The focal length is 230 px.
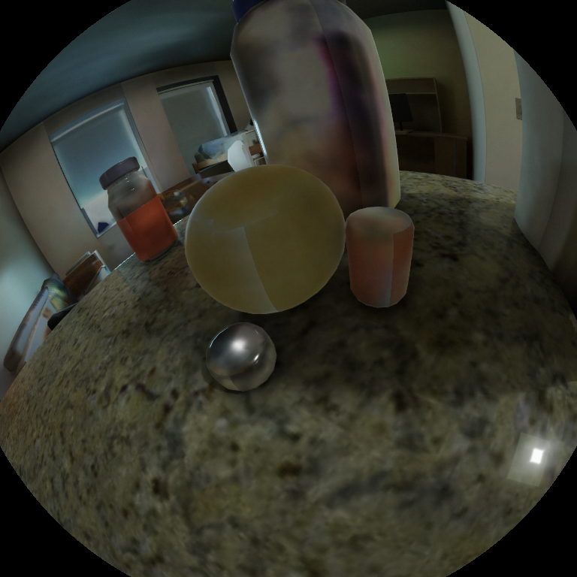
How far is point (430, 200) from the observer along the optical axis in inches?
5.82

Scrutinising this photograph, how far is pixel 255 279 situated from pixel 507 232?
6.35 inches

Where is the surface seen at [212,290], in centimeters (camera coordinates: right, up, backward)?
(-2.7, -0.1, -7.6)

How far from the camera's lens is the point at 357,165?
0.10m

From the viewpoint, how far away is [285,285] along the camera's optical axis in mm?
70

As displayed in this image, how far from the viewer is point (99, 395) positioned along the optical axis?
0.09 m

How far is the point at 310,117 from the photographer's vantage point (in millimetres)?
90

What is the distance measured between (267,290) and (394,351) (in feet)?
0.16

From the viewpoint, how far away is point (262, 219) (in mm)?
62

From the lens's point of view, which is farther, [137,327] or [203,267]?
[137,327]

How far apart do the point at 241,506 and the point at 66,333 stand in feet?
0.81

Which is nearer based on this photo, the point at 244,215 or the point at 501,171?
the point at 244,215

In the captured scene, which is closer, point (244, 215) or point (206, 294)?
point (244, 215)

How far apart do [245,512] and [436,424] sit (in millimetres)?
62

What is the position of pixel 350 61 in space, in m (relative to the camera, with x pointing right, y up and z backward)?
(0.029, 0.108, -0.066)

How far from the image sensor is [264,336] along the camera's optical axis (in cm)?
7.7

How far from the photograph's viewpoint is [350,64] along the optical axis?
6.7cm
